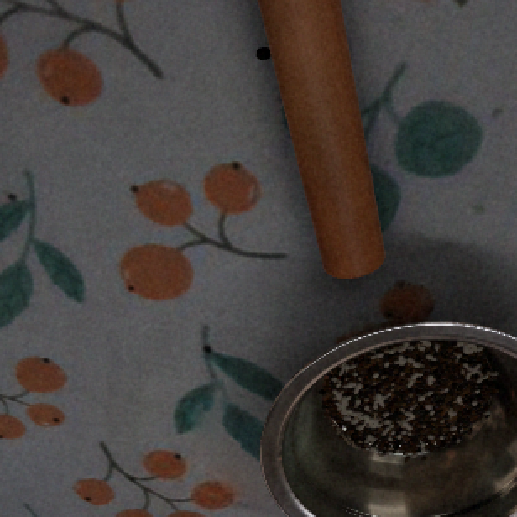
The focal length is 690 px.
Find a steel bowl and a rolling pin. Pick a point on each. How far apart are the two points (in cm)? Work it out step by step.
Steel bowl: at (390, 509), depth ≈ 32.7 cm
Rolling pin: at (344, 207), depth ≈ 24.8 cm
Difference across the image ≈ 13.6 cm
Depth difference = 32.7 - 24.8 = 7.9 cm
Distance = √(difference across the image² + depth difference²) = √(13.6² + 7.9²) = 15.7 cm
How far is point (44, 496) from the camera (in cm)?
36.1
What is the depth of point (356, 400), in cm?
32.2
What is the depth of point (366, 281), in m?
0.29
